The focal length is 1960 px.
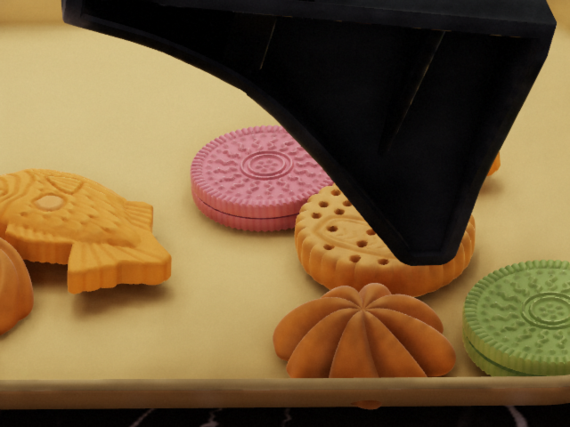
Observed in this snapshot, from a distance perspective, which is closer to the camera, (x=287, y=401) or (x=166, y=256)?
(x=287, y=401)

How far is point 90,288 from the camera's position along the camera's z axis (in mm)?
525

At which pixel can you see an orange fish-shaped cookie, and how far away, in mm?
(113, 242), 533 mm

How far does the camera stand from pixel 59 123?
2.009ft

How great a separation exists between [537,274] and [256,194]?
8.7 centimetres

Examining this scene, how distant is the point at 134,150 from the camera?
23.48 inches

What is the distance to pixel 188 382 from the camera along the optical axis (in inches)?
18.86

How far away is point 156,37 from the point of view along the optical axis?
1.287ft

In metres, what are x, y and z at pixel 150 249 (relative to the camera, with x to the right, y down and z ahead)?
(-0.036, 0.010, 0.532)

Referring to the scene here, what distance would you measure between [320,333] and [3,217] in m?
0.10

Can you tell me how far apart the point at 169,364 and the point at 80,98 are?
144mm

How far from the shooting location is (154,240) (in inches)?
21.09

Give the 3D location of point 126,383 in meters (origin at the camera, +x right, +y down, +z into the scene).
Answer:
(-0.039, 0.042, 0.480)

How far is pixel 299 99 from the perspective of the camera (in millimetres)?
429

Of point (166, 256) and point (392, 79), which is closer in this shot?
point (392, 79)

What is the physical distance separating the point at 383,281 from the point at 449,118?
0.09 meters

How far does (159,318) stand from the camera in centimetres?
52.4

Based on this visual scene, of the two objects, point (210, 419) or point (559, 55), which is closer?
point (210, 419)
